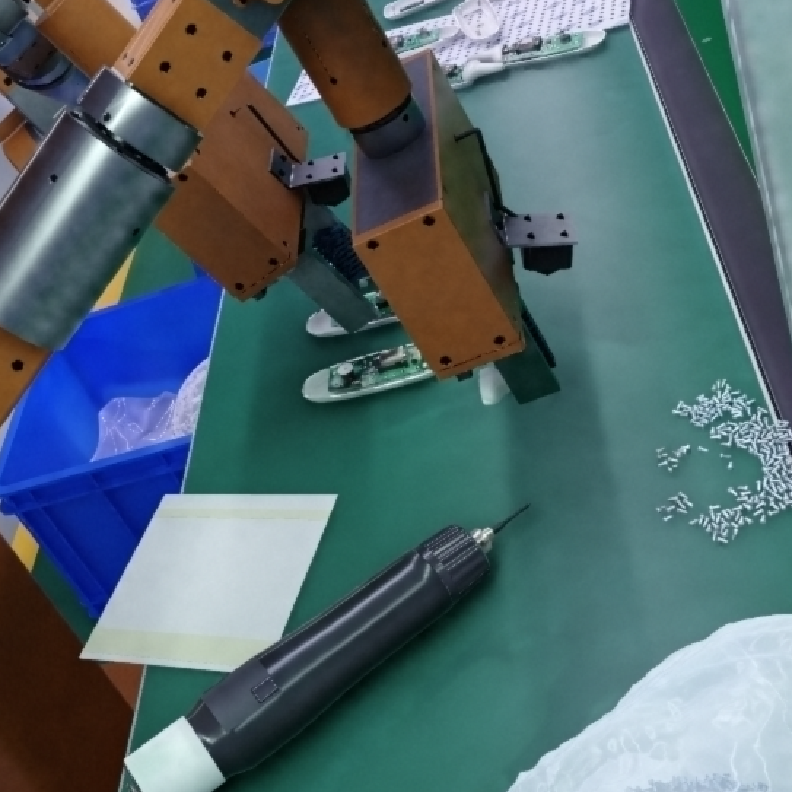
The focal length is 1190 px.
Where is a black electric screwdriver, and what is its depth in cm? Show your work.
Position in the image: (254, 731)
Endpoints: (307, 622), (354, 684)
Size in the image = √((354 − 307)² + (684 − 622)²) = 78 px
True size ≈ 3.6 cm
Depth = focal length × true size ÷ size in the image = 1190 × 3.6 ÷ 78 = 54.9 cm
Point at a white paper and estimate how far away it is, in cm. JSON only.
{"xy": [218, 582], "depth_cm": 68.3}
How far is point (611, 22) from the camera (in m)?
1.015
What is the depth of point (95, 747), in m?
0.982
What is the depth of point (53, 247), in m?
0.472
